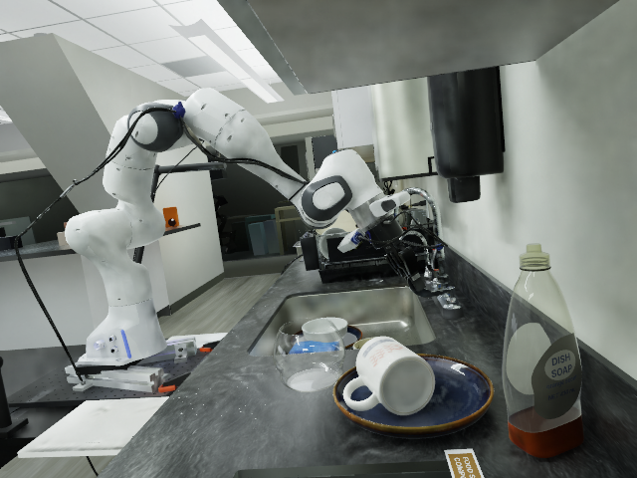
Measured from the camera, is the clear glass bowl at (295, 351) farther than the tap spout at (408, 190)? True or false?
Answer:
False
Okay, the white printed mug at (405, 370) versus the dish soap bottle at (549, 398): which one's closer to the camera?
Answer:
dish soap bottle
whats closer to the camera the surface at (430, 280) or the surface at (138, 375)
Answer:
surface at (138, 375)
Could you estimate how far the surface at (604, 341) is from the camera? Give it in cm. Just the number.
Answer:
48
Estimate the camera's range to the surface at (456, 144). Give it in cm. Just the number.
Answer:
73
